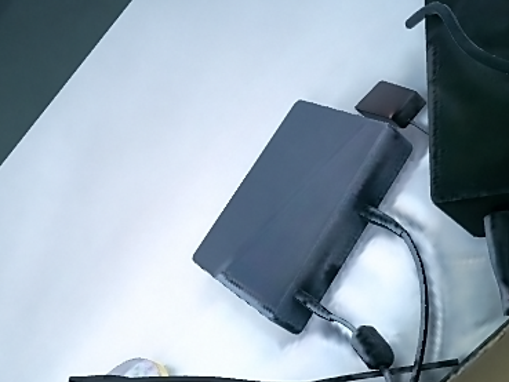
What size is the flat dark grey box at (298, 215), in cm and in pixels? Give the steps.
True size ≈ 14.7 cm
Endpoints: (242, 300), (365, 117)
Apparent size = √((365 - 242)² + (300 - 117)²) = 220 px
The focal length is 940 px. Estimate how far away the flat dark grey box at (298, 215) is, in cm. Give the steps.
Distance = focal length · true size / apparent size = 940 · 14.7 / 220 = 62.8 cm
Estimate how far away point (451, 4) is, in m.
0.586
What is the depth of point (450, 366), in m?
0.518
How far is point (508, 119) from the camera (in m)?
0.508
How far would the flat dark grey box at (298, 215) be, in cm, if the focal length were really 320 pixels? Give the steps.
Distance = focal length · true size / apparent size = 320 · 14.7 / 220 = 21.4 cm
